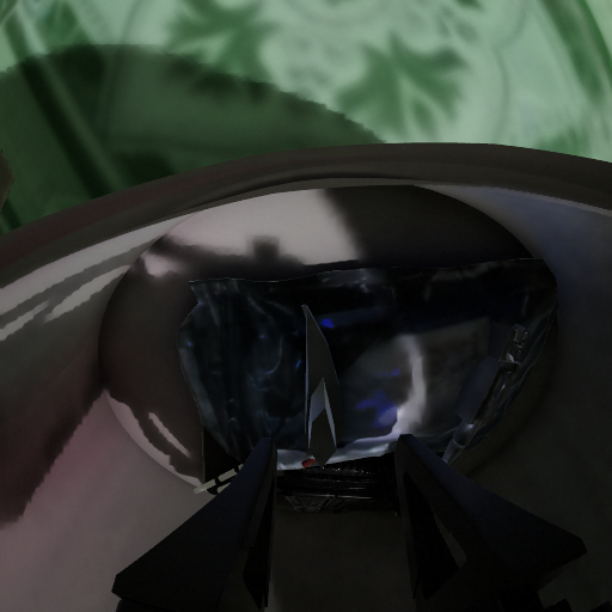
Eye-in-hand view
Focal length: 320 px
[INFO] TCP to point (398, 334) along tool axis: 1.1 centimetres
[INFO] gripper-frame offset to point (543, 292): 8.8 centimetres right; 5.8 centimetres up; 1.8 centimetres forward
[INFO] sideways move to point (51, 84): 12.3 centimetres left
